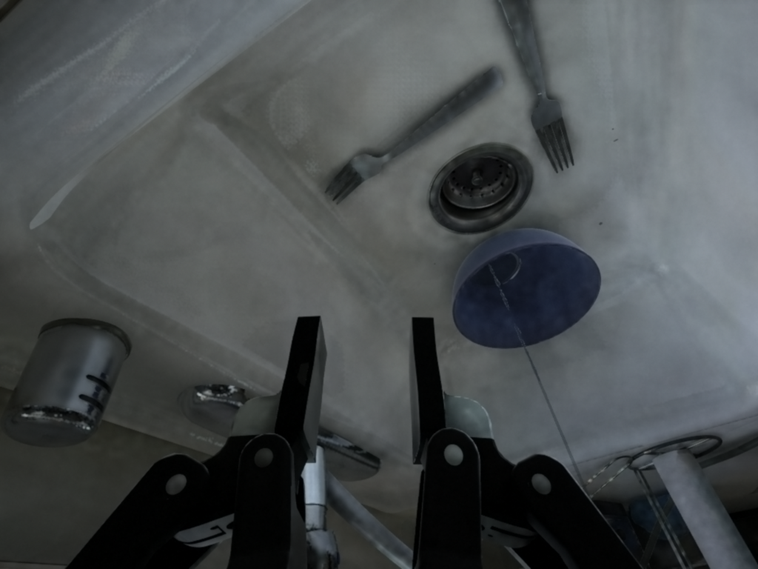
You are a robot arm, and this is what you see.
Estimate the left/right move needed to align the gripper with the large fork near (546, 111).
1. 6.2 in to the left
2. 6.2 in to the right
2. 6.2 in to the right
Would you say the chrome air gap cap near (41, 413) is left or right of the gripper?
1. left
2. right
1. left
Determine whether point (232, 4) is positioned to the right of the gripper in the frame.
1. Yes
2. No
2. No
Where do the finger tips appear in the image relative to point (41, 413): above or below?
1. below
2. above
2. above
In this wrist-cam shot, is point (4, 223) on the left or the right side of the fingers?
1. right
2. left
2. left
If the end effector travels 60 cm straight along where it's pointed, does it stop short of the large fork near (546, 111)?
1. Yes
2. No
2. No
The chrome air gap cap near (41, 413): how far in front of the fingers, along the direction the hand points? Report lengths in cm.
0.9 cm
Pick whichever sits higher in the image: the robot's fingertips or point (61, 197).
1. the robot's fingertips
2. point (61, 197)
2. point (61, 197)
